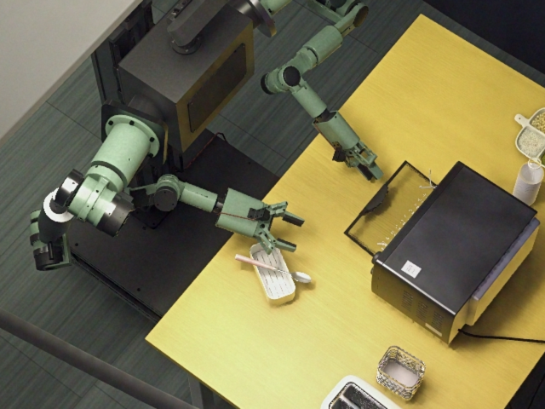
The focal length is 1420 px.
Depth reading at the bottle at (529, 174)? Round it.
~347 cm.

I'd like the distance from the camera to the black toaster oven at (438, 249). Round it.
~333 cm.

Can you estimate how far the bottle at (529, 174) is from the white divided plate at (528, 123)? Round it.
~26 cm.

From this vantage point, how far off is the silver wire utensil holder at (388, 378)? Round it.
~339 cm.

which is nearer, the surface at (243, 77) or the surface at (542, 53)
The surface at (243, 77).

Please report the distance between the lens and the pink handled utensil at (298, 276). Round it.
~347 cm.

